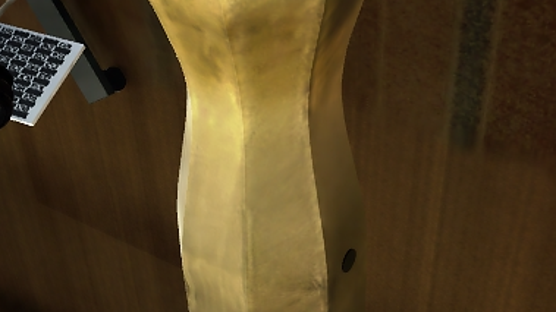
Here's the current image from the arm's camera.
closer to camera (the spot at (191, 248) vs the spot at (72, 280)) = The spot at (191, 248)
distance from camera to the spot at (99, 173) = 1.68m
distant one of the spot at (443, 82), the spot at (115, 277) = The spot at (115, 277)
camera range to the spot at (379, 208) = 1.25m
